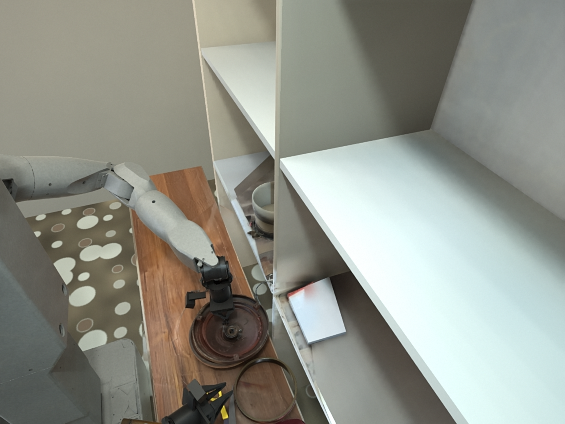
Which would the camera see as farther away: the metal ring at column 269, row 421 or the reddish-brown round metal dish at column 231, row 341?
the reddish-brown round metal dish
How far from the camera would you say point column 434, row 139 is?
around 30.7 inches
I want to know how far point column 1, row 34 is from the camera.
around 65.6 inches
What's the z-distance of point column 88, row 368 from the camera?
around 44.4 inches
